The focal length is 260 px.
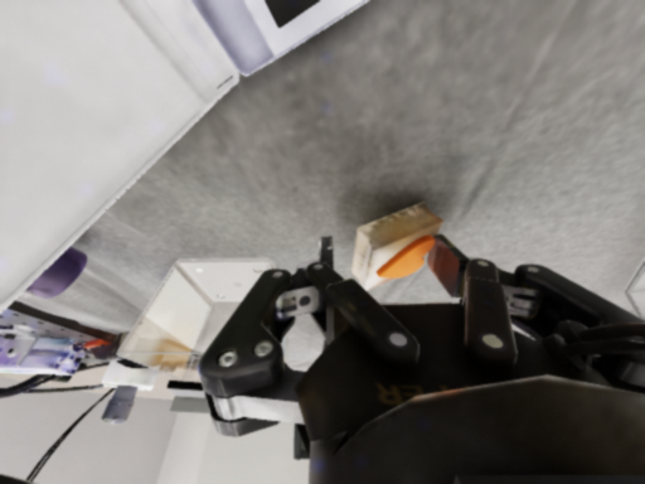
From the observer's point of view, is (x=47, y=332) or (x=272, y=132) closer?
(x=272, y=132)

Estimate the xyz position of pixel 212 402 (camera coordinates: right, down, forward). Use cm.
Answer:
(-3.3, 4.9, 7.8)

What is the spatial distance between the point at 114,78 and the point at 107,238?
0.159m

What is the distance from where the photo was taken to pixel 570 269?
21.9cm

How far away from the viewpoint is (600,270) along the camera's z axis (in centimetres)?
21.9

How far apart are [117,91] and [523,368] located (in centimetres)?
14.9

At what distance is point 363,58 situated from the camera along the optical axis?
0.101 metres

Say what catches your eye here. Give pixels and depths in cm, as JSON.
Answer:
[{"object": "tan wooden block", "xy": [402, 237], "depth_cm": 14.3}]

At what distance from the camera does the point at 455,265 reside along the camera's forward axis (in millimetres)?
132

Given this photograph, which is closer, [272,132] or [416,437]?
[416,437]

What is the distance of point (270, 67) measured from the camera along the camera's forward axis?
0.104m

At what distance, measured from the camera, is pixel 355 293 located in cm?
9.4

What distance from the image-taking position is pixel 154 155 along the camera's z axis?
0.321ft

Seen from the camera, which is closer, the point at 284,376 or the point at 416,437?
the point at 416,437

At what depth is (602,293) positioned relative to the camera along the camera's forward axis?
25.2 cm

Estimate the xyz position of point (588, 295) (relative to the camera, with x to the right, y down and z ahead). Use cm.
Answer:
(9.7, 2.0, 9.4)

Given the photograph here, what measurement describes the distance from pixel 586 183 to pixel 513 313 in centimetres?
9.6

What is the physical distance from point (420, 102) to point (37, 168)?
0.454 feet
